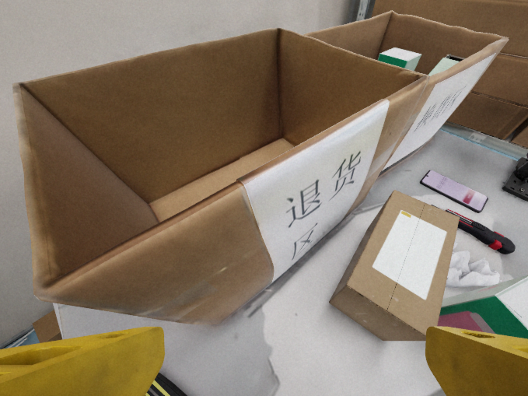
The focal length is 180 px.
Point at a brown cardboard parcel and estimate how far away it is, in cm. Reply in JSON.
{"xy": [410, 271], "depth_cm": 25.7}
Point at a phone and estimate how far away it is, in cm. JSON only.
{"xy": [435, 183], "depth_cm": 53.5}
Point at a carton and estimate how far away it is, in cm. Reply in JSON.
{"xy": [488, 117], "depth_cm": 87.4}
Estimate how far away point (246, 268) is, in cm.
22.3
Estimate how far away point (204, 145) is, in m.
0.476
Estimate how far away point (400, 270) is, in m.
0.258
